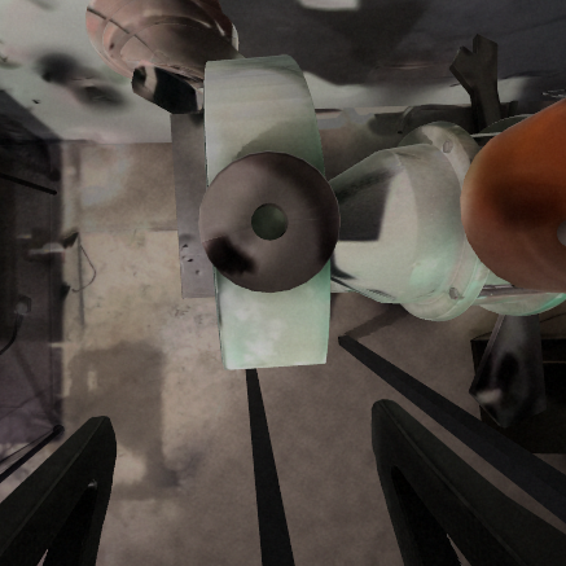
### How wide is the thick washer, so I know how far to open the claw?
5.3 cm.

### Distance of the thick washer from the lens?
12.7 cm.

